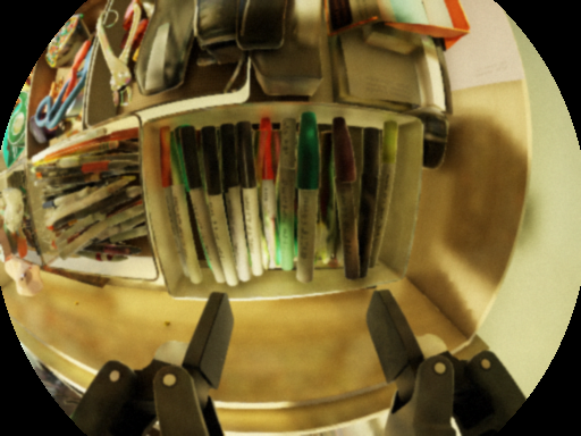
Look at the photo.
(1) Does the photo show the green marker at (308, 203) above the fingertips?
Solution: yes
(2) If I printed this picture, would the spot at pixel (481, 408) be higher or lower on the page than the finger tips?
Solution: lower
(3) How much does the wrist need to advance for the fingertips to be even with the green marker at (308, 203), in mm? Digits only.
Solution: 75
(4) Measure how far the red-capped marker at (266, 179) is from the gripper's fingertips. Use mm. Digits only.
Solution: 105
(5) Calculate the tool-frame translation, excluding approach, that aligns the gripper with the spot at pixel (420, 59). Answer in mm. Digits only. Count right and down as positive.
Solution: [118, -158]
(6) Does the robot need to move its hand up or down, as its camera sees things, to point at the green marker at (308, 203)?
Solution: up
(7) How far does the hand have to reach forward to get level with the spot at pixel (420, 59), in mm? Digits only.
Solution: 107
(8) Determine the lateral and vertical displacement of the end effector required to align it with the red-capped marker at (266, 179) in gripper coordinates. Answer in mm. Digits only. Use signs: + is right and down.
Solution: [-25, -33]
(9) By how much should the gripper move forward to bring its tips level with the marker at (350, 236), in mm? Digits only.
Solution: 75
